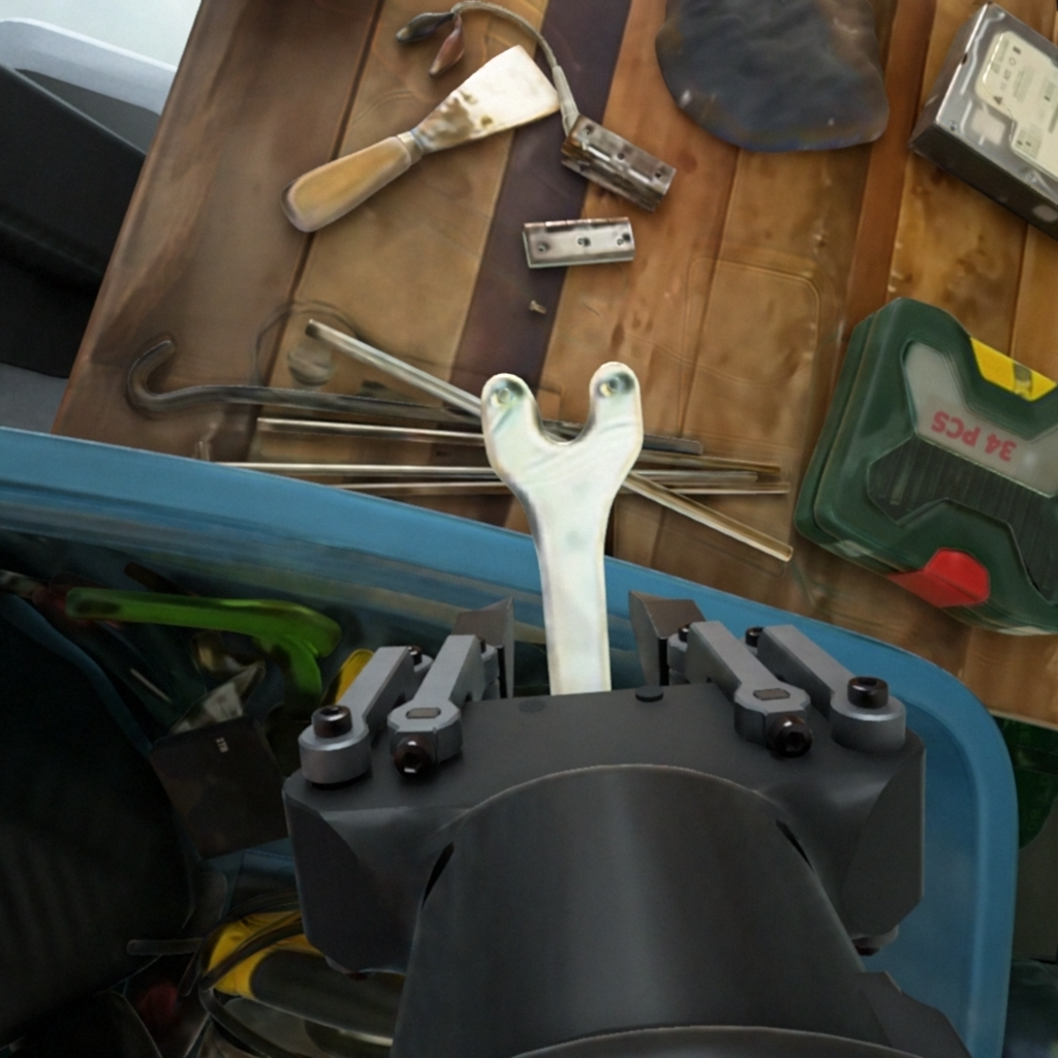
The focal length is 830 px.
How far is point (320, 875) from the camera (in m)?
0.12
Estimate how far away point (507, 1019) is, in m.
0.06
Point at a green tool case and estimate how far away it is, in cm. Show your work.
Location: (943, 474)
Endpoints: (917, 596), (998, 351)
Size in pixels = sqrt((998 - 917)**2 + (596 - 351)**2) = 258 px
Physical size ~ 15.0 cm
Distance = focal length * physical size / size in pixels = 830 * 15.0 / 258 = 48.3 cm
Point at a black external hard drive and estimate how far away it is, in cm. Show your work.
Location: (216, 780)
Endpoints: (171, 802), (281, 771)
Size in pixels = sqrt((281 - 171)**2 + (802 - 771)**2) = 114 px
Physical size ~ 8.4 cm
Distance = focal length * physical size / size in pixels = 830 * 8.4 / 114 = 61.2 cm
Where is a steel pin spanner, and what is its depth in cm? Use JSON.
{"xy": [577, 510], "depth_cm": 23.8}
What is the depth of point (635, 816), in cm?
8.3
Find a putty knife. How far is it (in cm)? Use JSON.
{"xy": [472, 110], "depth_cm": 47.6}
